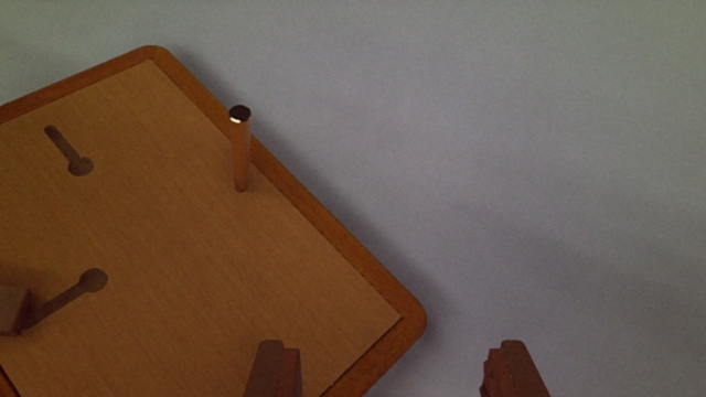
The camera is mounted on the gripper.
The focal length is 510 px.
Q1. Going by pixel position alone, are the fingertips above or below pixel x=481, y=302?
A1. below

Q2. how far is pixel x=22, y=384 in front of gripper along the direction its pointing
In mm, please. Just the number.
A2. 33

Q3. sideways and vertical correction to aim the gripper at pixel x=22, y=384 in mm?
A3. left 102; down 43

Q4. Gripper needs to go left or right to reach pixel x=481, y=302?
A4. right

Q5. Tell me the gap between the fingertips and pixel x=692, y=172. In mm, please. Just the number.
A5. 133

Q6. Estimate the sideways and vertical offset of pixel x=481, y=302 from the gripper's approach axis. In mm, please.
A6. right 40; down 52

